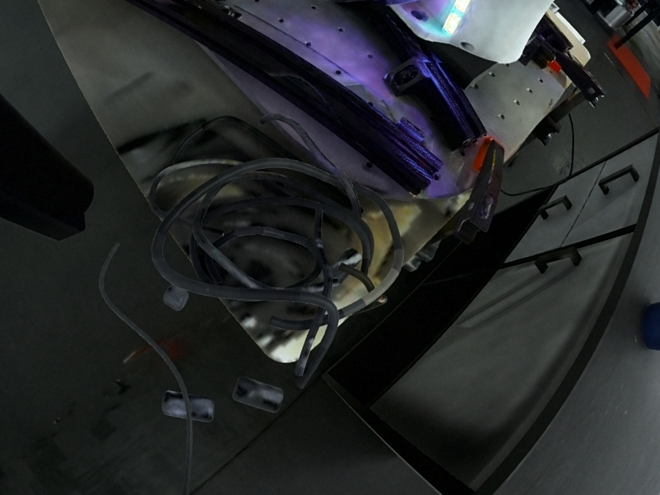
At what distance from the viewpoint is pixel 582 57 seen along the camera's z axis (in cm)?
39.0

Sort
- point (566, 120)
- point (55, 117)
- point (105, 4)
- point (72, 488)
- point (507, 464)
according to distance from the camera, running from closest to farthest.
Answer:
point (507, 464)
point (105, 4)
point (72, 488)
point (55, 117)
point (566, 120)

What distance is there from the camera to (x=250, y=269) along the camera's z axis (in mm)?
224

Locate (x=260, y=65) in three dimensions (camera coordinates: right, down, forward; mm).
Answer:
(-51, -136, 221)

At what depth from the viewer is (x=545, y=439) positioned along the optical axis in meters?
0.218

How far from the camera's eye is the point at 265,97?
0.791 feet

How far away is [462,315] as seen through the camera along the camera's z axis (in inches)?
23.24

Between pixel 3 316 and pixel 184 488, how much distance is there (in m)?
1.227

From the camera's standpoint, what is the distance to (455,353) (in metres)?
0.485

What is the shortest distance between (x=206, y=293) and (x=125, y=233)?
93.2cm

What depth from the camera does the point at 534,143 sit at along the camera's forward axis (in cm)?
127.5

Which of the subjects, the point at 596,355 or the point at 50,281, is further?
the point at 50,281

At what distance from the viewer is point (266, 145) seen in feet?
0.799

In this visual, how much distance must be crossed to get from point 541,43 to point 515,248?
44.6 centimetres

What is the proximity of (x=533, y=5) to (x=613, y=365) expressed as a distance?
0.349 metres

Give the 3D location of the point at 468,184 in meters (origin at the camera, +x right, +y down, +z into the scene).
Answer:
(0.116, -0.052, 0.263)

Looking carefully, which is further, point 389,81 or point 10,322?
point 10,322
